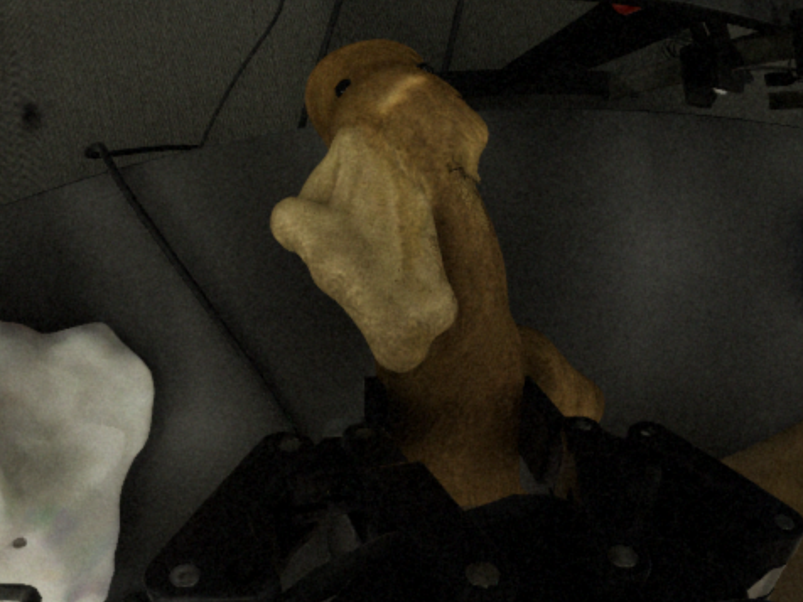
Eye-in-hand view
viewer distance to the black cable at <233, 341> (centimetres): 34.2
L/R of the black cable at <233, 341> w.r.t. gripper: left
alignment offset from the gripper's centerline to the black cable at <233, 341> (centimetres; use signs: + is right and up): (-12.2, -3.5)
